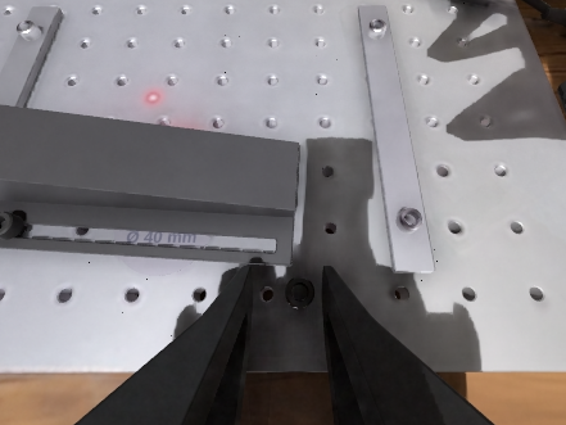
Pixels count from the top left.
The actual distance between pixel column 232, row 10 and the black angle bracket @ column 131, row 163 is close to 11.5 cm.
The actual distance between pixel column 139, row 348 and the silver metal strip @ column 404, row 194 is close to 11.4 cm.
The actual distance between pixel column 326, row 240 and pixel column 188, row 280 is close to 5.5 cm.
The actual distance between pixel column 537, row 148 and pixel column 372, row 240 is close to 8.9 cm.
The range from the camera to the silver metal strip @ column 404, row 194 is 12.8 cm.
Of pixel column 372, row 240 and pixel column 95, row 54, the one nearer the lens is pixel column 372, row 240.
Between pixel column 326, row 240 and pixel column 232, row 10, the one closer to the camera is pixel column 326, row 240.
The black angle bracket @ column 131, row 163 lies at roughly 11.6 cm from the camera.
